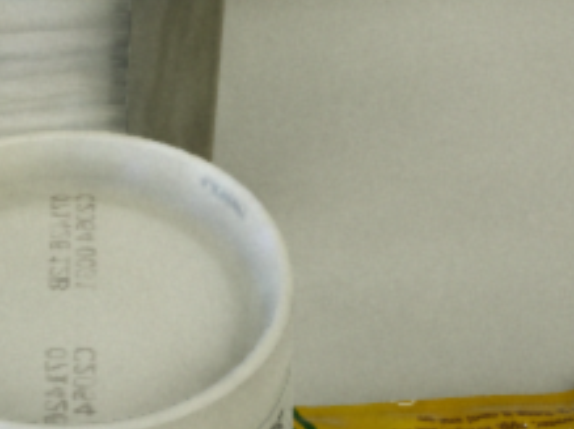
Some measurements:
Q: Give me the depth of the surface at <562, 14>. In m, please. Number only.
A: 0.487
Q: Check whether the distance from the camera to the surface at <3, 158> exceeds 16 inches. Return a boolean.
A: False
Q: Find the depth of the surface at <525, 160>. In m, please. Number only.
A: 0.408
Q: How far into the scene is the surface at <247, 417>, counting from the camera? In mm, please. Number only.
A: 145
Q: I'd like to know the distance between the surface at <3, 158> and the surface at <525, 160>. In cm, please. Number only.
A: 26.4
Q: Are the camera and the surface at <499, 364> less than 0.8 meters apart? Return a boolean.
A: True
